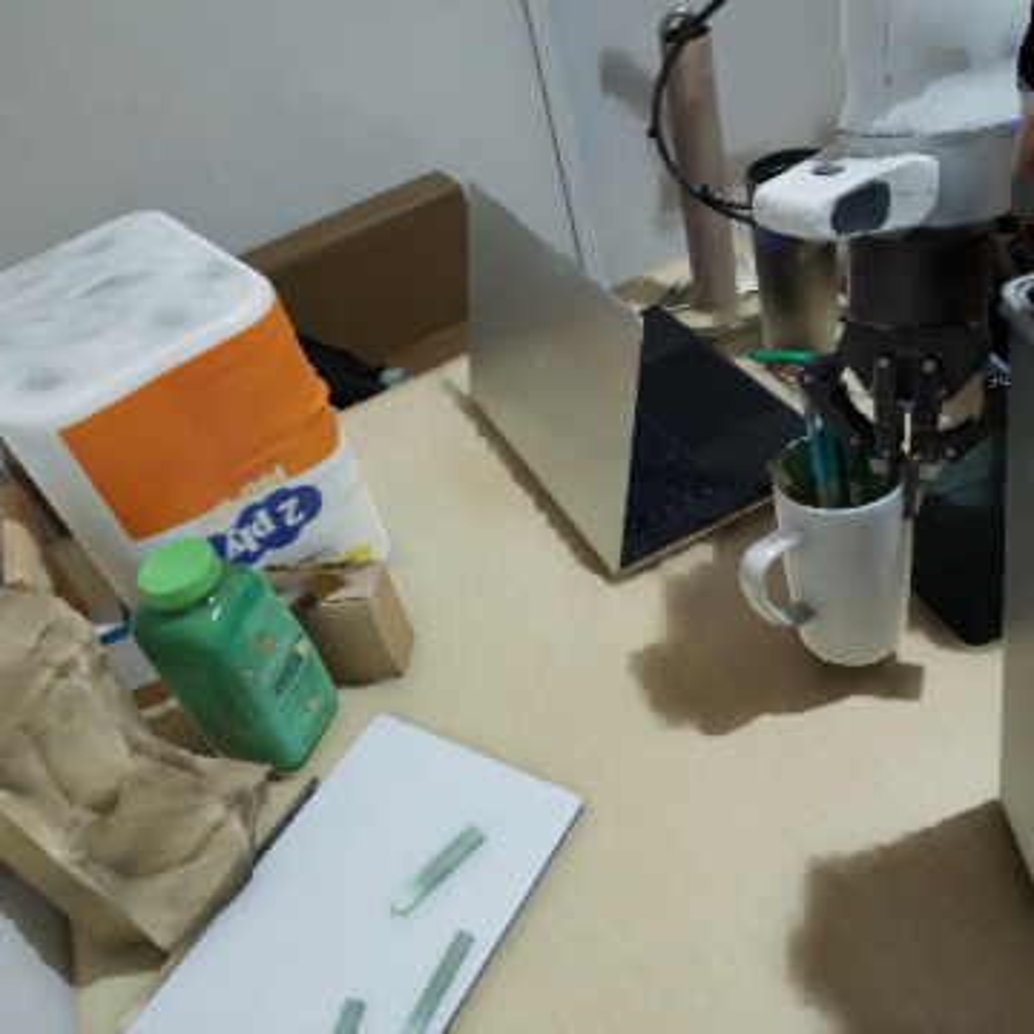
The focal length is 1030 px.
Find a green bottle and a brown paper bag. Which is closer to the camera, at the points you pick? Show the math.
Green bottle: pixel (254, 662), depth ≈ 72.3 cm
Brown paper bag: pixel (96, 808), depth ≈ 64.8 cm
Compare the depths: 64.8 < 72.3
Closer to the camera: brown paper bag
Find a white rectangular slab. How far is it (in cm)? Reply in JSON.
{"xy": [348, 940], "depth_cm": 66.9}
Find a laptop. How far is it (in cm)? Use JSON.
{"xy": [662, 423], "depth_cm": 98.1}
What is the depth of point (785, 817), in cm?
66.8
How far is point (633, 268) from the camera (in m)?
2.25
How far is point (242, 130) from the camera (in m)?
1.68
